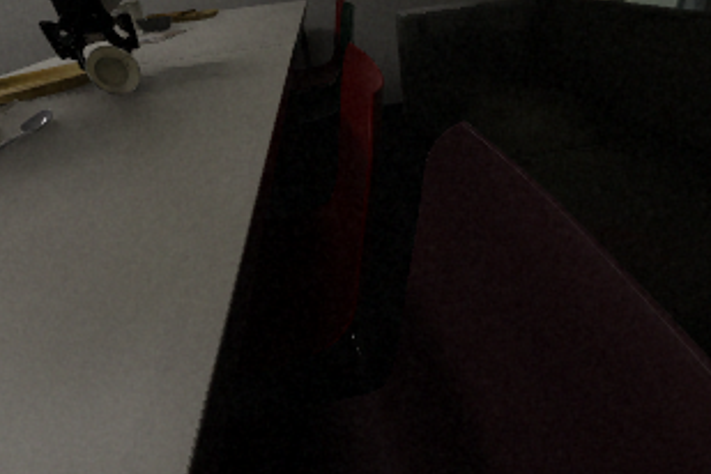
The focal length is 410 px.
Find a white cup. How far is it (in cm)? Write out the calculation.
Pixel: (106, 72)
Edges: (112, 46), (112, 93)
Size in pixels = 93 - 46 = 47 px
Physical size: about 8.2 cm
Depth = focal length * physical size / size in pixels = 410 * 8.2 / 47 = 71.5 cm
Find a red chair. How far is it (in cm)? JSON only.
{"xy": [314, 291], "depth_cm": 72.2}
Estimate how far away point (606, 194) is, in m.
1.044
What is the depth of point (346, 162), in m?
0.826
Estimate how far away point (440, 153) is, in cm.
33.4
